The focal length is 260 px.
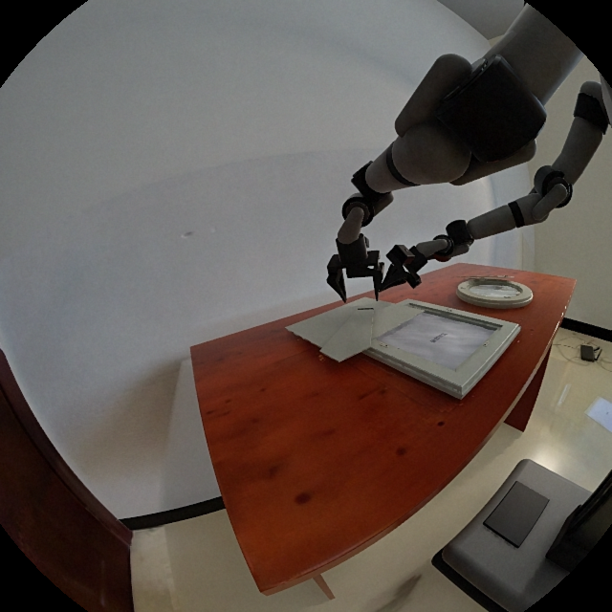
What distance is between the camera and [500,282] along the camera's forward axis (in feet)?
2.132

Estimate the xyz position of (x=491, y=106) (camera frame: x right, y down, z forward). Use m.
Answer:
(0.129, -0.139, 0.108)

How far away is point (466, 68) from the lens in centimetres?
10.9

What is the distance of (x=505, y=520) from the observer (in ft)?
1.266

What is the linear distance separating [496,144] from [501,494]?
35.63 inches

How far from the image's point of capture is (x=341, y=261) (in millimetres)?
499

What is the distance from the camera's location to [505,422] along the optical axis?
93.3 centimetres

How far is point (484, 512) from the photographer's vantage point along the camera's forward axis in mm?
455

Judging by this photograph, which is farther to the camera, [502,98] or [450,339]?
[450,339]

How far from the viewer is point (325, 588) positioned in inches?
13.82

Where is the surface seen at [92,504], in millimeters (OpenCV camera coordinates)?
(-770, 715, 500)

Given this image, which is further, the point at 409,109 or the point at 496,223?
the point at 496,223

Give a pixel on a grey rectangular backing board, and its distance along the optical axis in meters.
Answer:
(358, 321), 0.534 meters

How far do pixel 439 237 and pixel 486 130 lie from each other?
18.37 inches

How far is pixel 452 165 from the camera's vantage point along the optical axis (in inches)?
7.12

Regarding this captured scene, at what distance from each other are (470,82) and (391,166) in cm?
15.1

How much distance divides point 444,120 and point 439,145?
0.025 meters

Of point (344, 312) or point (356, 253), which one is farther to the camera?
point (344, 312)
